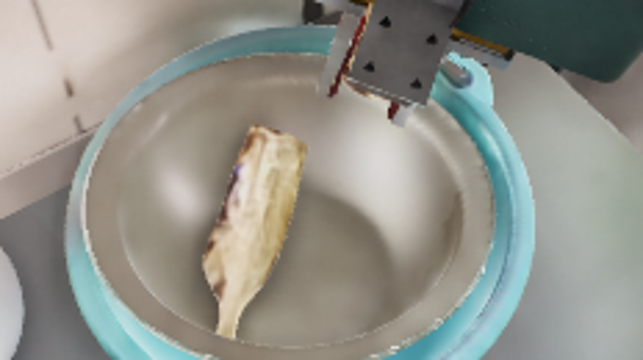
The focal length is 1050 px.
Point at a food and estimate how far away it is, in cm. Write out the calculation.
Pixel: (245, 234)
Edges: (216, 221), (282, 244)
Apparent size = √((282 - 216)² + (244 - 221)²) = 70 px
Actual size ≈ 3.5 cm
Distance from the camera = focal length · actual size / apparent size = 1050 · 3.5 / 70 = 52.5 cm
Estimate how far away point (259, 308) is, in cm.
51.2
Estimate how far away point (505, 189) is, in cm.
49.5
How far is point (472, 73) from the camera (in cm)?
53.5
